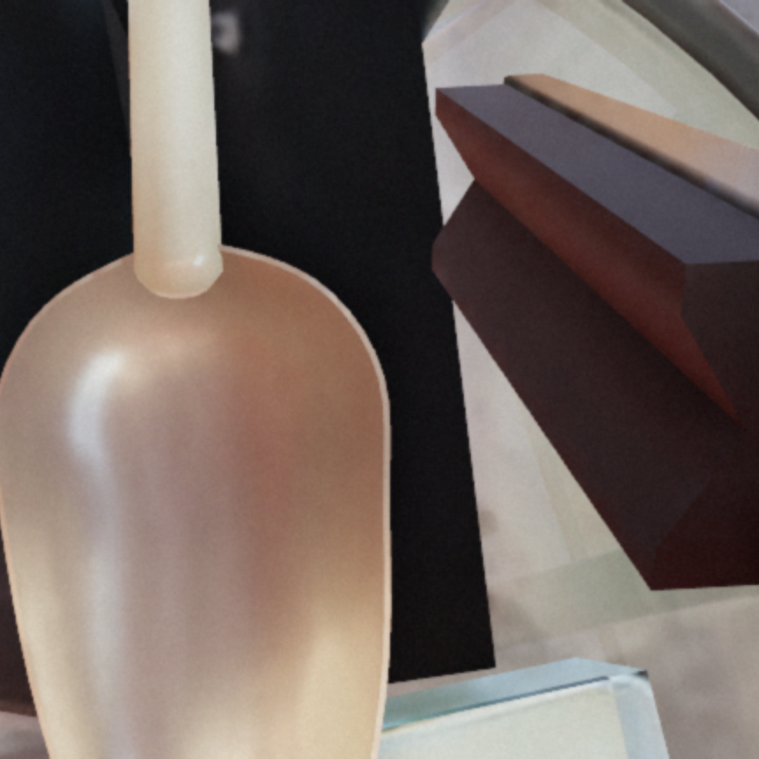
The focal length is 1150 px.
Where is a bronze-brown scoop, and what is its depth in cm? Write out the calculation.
Location: (222, 622)
Edges: (0, 381), (384, 378)
Apparent size = √((384 - 0)² + (381 - 378)²) = 384 px
Real size ≈ 6.1 cm
Depth = focal length × real size / apparent size = 1150 × 6.1 / 384 = 18.3 cm
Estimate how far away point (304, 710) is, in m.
0.192
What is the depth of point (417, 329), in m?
0.214
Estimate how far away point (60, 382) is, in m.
0.196
